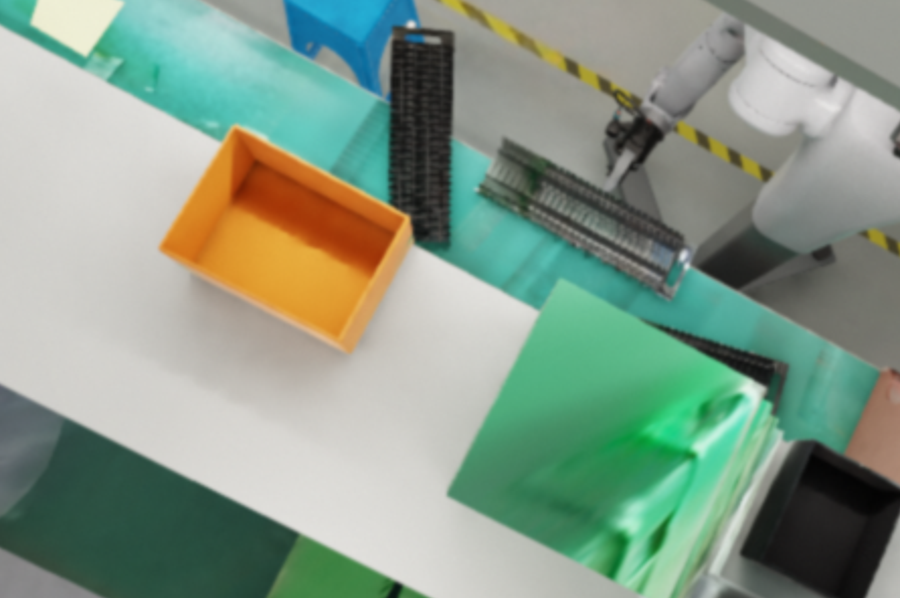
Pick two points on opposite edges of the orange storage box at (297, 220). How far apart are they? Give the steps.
Actual size ~ 18.7 cm
Edges: (253, 304), (324, 172)
Size in pixels = sqrt((324 - 253)**2 + (304 - 172)**2) = 150 px
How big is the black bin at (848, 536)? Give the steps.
Actual size ~ 18.4 cm
Edges: (797, 585), (854, 460)
Size in pixels = sqrt((854 - 797)**2 + (585 - 460)**2) = 137 px
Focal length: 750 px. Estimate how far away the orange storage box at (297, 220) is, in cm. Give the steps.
Depth = focal length * actual size / size in pixels = 750 * 18.7 / 150 = 93.5 cm
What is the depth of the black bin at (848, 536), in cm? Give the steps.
Depth = focal length * actual size / size in pixels = 750 * 18.4 / 137 = 100.7 cm
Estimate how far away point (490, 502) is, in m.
0.830
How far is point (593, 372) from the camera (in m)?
0.859
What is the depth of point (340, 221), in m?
1.013
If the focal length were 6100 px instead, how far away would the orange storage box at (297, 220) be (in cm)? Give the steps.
Depth = focal length * actual size / size in pixels = 6100 * 18.7 / 150 = 760.5 cm
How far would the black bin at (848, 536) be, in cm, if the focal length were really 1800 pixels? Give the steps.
Depth = focal length * actual size / size in pixels = 1800 * 18.4 / 137 = 241.8 cm
